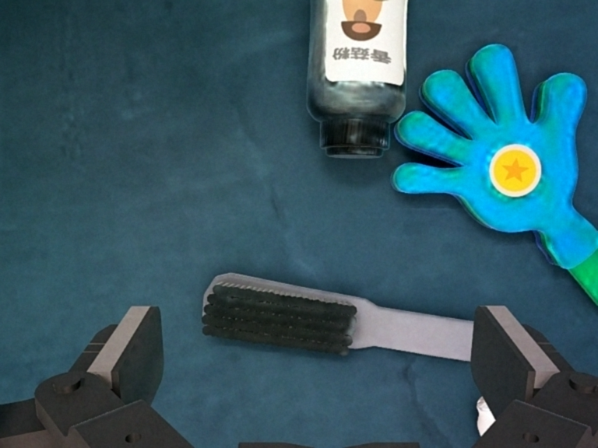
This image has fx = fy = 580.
Q1. The gripper tips — how far from the point at (x=349, y=216)? Round it.
A1. About 9 inches

Q2. How far to the left or right of where the gripper is pointing is the point at (x=497, y=243)? Round it.
A2. Right 5 inches

Q3. Does the TCP fall short of the point at (x=497, y=243) after 17 inches along its heading? Return a boolean.
A3. False

Q4. Euclidean distance, fingertips → the point at (x=142, y=61)? Round it.
A4. About 11 inches

